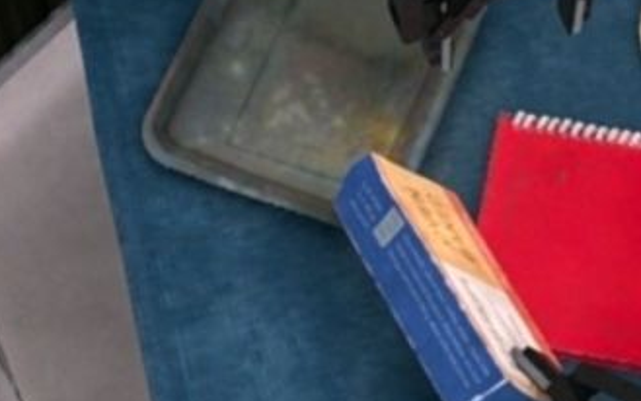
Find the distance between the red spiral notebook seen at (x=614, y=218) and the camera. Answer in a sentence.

Along the camera's viewing axis, the red spiral notebook seen at (x=614, y=218) is 142 centimeters out.

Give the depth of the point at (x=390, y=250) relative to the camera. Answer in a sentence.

The point at (x=390, y=250) sits 126 centimeters from the camera.

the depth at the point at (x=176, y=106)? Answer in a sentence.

The point at (x=176, y=106) lies at roughly 148 centimeters from the camera.

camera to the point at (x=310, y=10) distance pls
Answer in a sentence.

The image puts the point at (x=310, y=10) at a depth of 152 centimeters.

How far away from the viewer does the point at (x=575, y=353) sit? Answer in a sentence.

The image puts the point at (x=575, y=353) at a depth of 137 centimeters.

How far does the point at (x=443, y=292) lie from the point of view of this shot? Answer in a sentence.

The point at (x=443, y=292) is at a depth of 122 centimeters.

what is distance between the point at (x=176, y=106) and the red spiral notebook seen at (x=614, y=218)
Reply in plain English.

Straight-line distance, the point at (x=176, y=106) to the red spiral notebook seen at (x=614, y=218): 31 centimeters.

